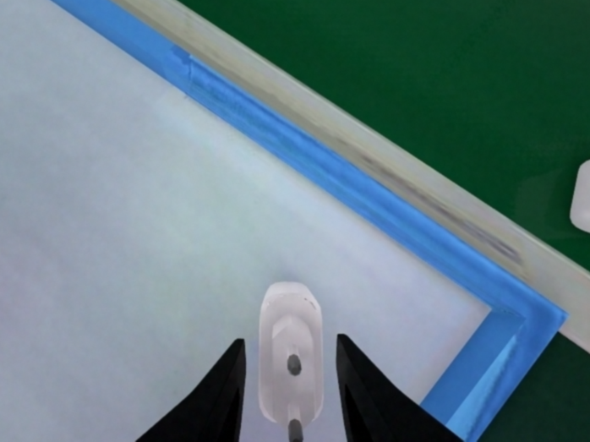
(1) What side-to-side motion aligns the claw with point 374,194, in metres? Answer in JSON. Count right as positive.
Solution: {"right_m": 0.048}
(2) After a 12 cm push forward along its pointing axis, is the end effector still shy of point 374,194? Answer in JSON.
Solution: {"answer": false}
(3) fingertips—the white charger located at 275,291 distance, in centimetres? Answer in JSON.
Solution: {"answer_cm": 2.7}
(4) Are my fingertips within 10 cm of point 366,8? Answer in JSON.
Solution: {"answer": false}
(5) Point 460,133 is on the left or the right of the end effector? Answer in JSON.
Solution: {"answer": "right"}
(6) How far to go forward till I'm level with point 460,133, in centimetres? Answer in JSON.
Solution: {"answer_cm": 12.0}
